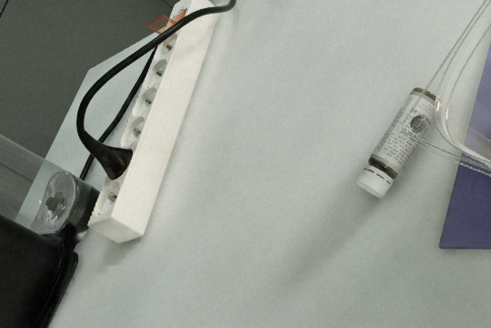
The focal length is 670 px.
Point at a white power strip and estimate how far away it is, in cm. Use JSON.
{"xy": [130, 205], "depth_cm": 66.8}
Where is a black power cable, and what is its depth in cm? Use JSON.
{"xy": [79, 127], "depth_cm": 66.3}
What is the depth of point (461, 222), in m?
0.402
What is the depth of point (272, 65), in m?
0.677
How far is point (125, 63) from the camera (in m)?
0.653
